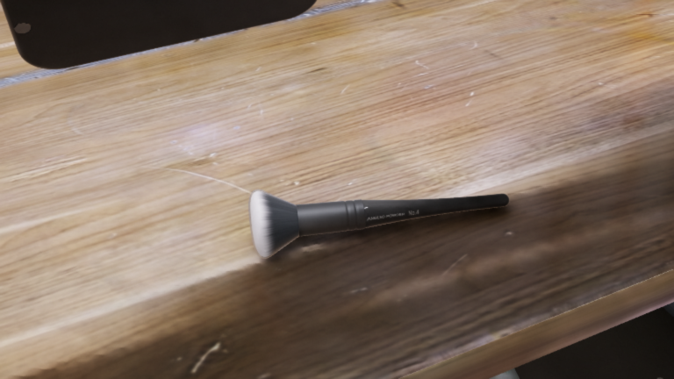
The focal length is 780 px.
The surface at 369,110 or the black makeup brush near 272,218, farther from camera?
surface at 369,110
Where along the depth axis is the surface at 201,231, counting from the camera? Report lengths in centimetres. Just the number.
45.1
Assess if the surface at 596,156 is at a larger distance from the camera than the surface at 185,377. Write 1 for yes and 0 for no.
1
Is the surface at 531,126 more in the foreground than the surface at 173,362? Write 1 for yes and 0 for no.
0
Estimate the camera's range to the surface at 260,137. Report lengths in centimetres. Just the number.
54.5
